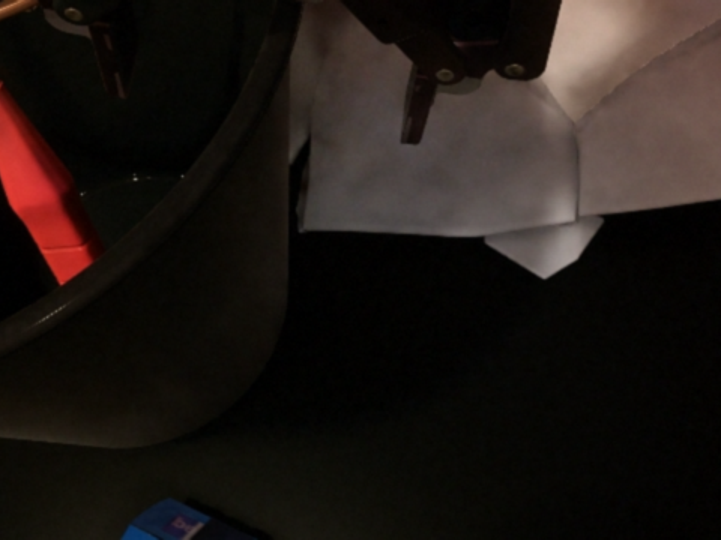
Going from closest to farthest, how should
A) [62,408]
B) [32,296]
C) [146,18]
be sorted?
[62,408]
[146,18]
[32,296]

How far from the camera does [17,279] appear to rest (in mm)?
535

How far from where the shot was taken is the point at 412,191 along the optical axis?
0.509 m

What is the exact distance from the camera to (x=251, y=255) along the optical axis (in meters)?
0.341

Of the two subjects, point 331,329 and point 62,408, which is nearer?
point 62,408

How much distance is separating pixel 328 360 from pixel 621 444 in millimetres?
163

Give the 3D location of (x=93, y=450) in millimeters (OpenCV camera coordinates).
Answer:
(-145, 98, 494)

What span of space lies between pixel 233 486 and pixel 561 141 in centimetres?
26.0

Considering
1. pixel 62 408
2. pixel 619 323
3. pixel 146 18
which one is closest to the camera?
pixel 62 408

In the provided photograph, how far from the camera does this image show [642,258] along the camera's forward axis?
1.660 ft

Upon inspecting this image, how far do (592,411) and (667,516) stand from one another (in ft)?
0.208

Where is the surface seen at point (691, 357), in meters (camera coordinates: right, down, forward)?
(0.178, 0.047, 0.480)

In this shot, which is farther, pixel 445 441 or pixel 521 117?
pixel 521 117

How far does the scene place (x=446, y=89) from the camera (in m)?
0.262

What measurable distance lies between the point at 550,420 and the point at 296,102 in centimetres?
24.0

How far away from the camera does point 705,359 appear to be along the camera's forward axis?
0.479m

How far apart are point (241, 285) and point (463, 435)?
0.181 meters

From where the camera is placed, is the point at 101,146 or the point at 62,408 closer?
the point at 62,408

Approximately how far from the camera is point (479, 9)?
0.245 metres

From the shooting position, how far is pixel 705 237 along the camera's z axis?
50.7 centimetres

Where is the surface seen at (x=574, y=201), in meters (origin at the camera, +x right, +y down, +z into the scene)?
(0.118, -0.038, 0.493)

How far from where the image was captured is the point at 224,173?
0.243 meters

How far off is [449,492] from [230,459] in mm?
118
